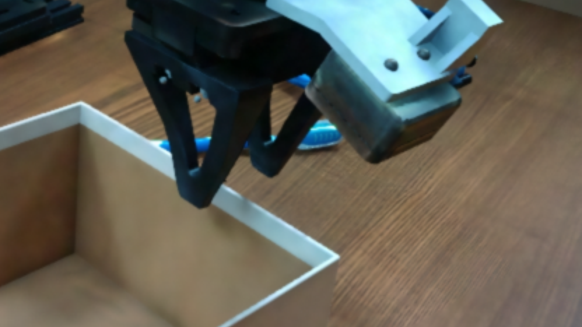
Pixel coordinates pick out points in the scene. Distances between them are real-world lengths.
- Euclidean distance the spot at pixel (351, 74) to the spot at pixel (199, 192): 4.4 inches
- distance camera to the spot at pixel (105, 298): 21.1 inches
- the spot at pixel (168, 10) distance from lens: 14.6 inches
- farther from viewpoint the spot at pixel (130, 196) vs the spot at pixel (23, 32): The spot at pixel (23, 32)
